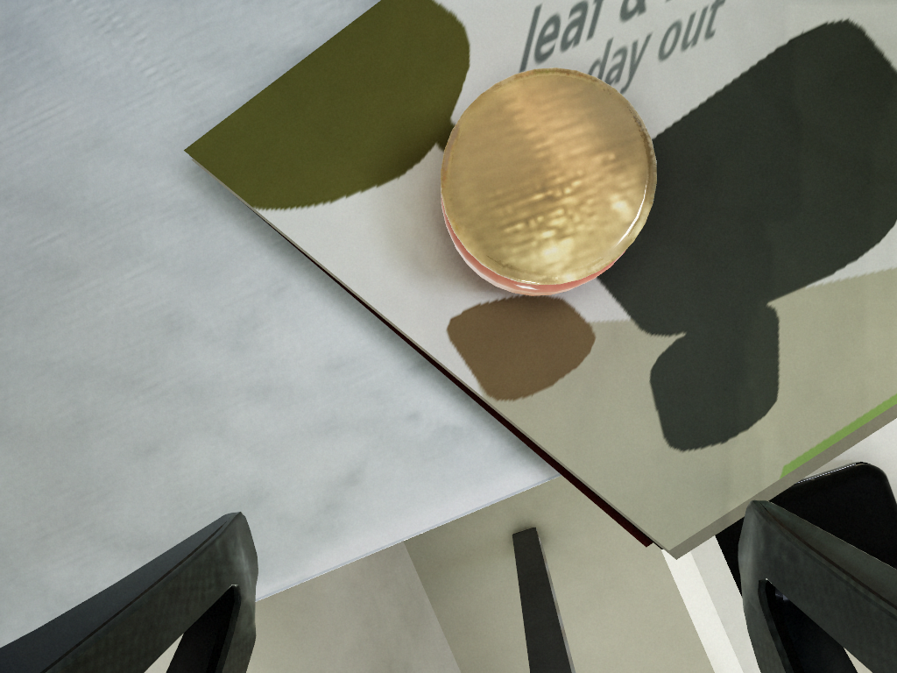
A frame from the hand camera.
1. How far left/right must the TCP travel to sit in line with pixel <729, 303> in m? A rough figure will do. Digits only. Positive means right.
0.08
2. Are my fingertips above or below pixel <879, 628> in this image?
above
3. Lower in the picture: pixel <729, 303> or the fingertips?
the fingertips
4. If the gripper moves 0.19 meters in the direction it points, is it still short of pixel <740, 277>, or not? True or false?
false
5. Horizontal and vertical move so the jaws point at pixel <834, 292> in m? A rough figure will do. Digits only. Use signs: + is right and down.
0.11, -0.01
